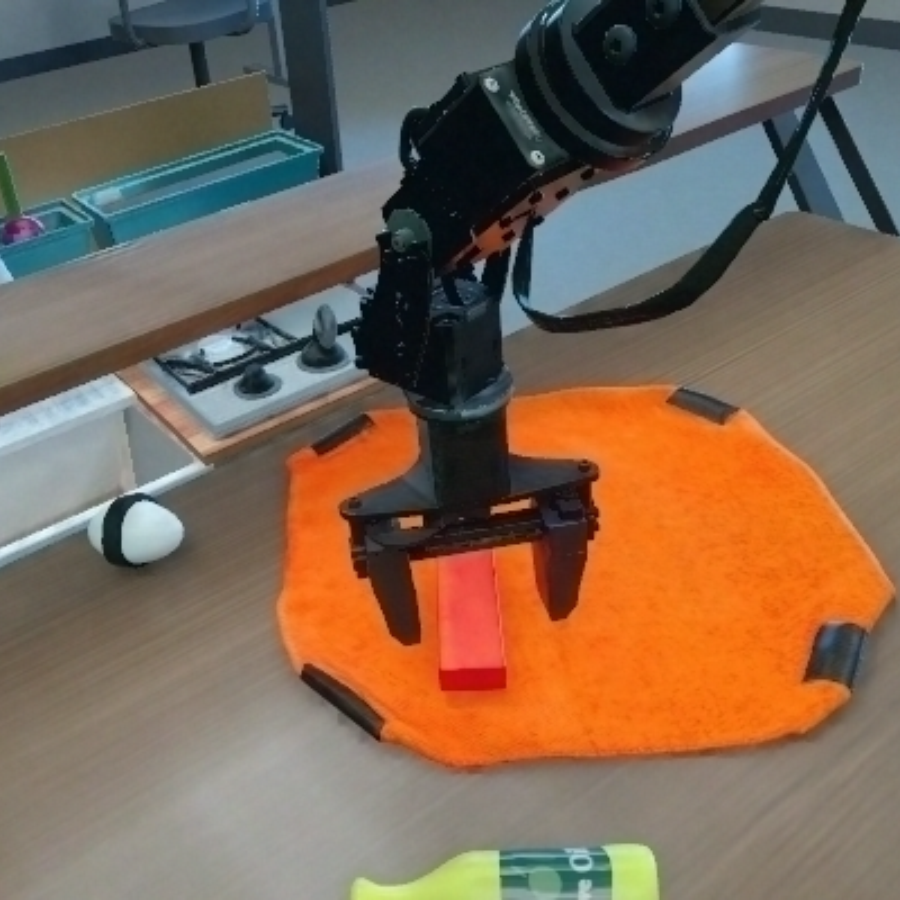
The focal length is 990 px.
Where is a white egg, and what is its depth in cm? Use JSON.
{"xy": [129, 520], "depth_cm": 52.0}
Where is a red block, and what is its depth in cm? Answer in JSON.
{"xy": [466, 586], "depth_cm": 47.9}
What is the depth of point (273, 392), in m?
0.969
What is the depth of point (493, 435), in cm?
36.1
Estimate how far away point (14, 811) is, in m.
0.418
